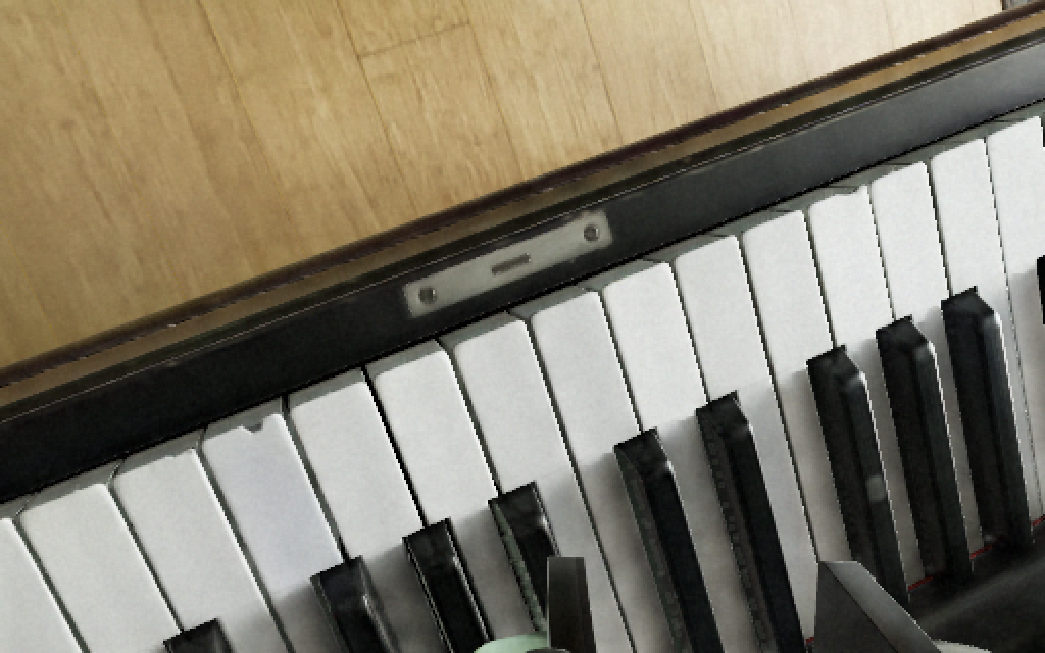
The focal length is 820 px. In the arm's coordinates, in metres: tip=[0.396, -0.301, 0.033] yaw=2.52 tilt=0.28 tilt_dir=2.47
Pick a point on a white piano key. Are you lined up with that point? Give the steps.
White piano key: at (347, 468)
Spot straight below the gripper: (553, 467)
Error right in the image ≈ -0.060 m
Error up in the image ≈ 0.004 m
Image right, in the arm's axes = (cos(yaw), sin(yaw)) = (cos(2.52), sin(2.52)) = (-0.813, 0.582)
Image up, in the arm's axes = (-sin(yaw), cos(yaw)) = (-0.582, -0.813)
Move = error right × image right + error up × image up = -0.060 × (-0.813, 0.582) + 0.004 × (-0.582, -0.813) = (0.046, -0.038) m
Target = tip + move = (0.396, -0.301) + (0.046, -0.038) = (0.442, -0.339) m
Length of the move = √(0.046² + (-0.038)²) = 0.060 m
Lined up (within 0.02 m)? 0.060 ≥ 0.02, so no
